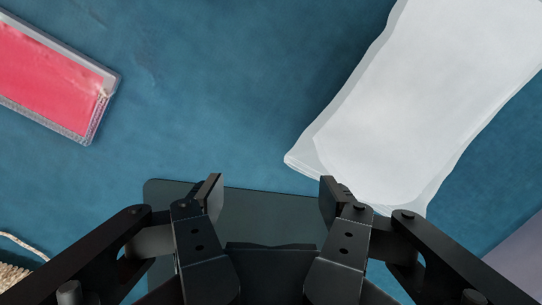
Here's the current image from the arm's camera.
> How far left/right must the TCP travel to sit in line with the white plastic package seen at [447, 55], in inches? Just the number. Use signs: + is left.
-5.5
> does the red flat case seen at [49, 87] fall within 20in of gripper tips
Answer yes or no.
yes
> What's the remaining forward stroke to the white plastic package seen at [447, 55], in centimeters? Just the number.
6.5
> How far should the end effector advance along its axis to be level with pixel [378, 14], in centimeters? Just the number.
11.6
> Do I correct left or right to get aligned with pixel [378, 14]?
right
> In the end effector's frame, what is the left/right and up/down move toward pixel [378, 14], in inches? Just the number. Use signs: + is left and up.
[-4.1, 5.1]
